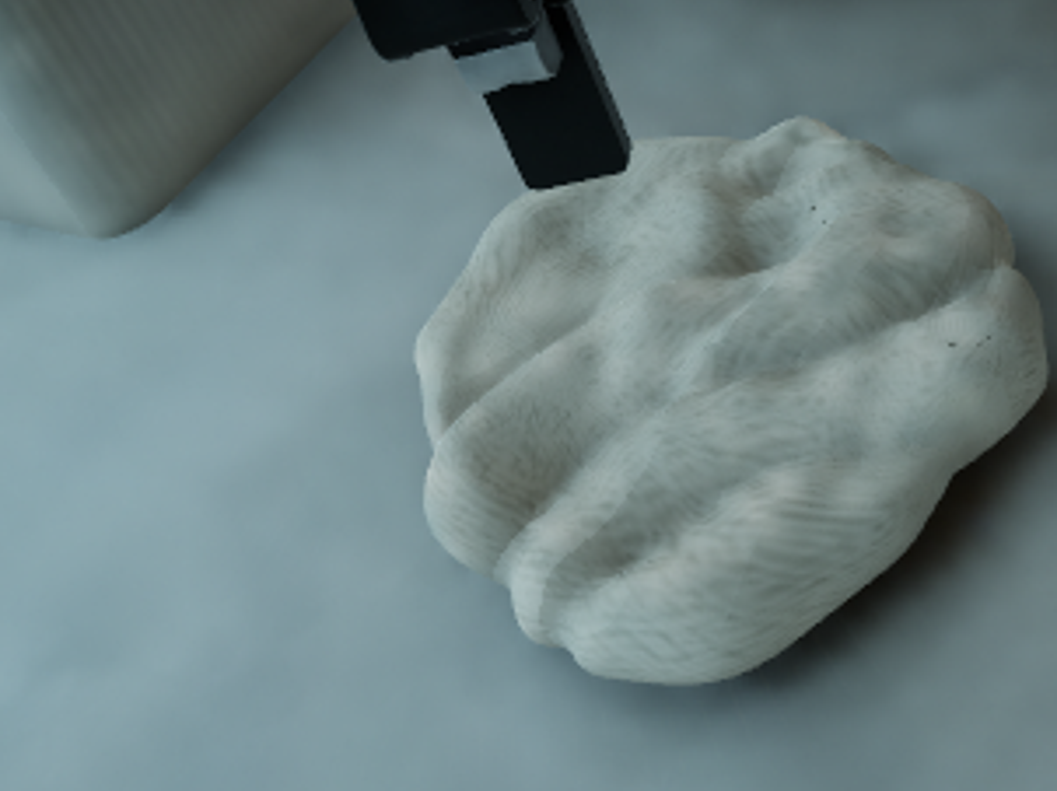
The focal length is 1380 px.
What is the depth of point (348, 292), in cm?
43.6
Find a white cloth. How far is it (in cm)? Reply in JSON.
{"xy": [705, 498], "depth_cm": 30.7}
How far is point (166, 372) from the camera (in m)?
0.434
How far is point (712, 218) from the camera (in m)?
0.362
